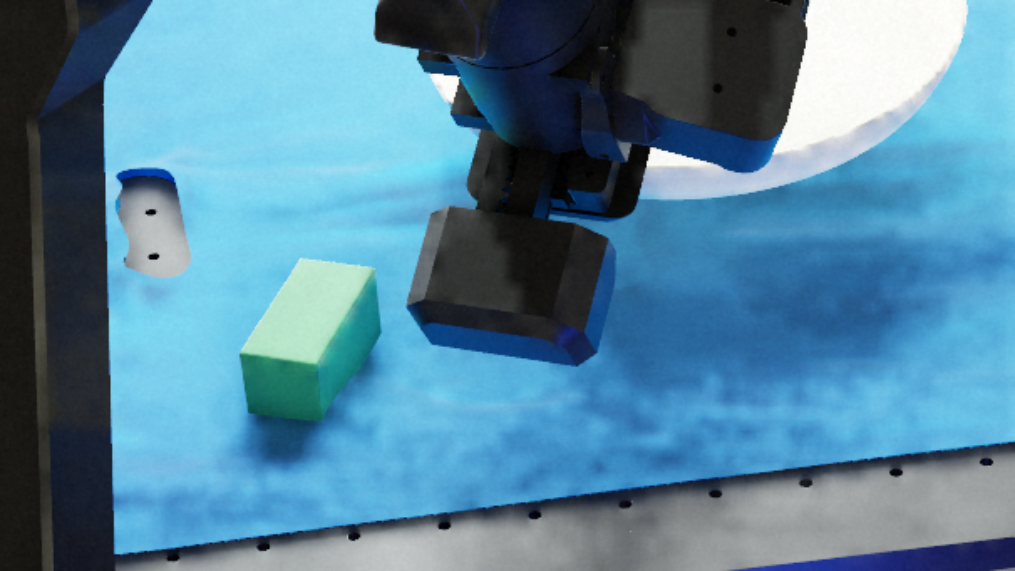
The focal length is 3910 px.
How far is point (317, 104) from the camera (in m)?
1.50
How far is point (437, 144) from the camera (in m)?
1.47
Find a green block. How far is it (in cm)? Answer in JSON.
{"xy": [322, 345], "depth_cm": 132.2}
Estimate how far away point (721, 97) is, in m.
1.24
